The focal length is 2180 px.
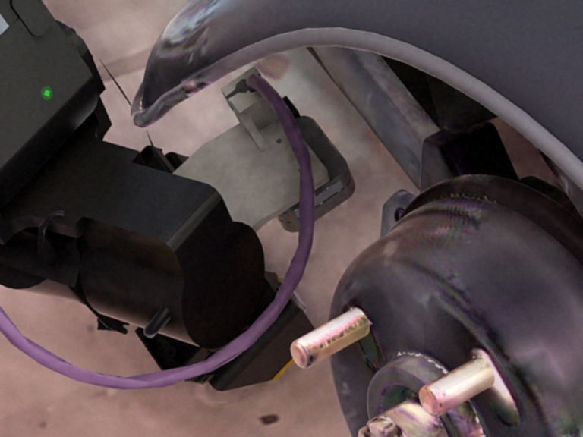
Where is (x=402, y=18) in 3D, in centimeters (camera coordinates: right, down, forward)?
(3.4, -6.1, 67.1)

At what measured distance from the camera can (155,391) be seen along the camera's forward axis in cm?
112.6

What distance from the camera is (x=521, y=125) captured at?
0.63 metres

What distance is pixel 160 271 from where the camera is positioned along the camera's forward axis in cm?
92.3

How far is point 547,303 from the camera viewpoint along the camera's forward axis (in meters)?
0.76

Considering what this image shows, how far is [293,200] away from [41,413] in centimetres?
19.1

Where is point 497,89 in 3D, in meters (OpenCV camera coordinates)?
(0.060, -0.038, 0.640)

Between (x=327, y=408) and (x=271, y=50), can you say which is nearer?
(x=271, y=50)

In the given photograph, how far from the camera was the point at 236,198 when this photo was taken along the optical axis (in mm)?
1035

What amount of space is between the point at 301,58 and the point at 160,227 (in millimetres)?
372

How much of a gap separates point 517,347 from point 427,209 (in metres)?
0.08

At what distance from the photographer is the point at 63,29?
0.95 metres

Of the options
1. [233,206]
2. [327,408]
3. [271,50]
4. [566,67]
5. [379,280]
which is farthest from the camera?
[327,408]

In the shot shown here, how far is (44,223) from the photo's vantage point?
93.6 cm

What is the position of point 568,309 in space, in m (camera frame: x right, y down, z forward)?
(0.097, 0.032, 0.763)

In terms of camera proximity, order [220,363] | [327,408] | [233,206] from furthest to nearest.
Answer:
[327,408]
[233,206]
[220,363]

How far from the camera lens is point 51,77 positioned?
931 millimetres

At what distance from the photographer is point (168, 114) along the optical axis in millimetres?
1239

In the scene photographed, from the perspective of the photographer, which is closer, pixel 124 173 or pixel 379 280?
pixel 379 280

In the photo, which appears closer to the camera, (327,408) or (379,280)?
(379,280)

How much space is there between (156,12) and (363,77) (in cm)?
34.1

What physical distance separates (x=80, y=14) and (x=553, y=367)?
60.1cm
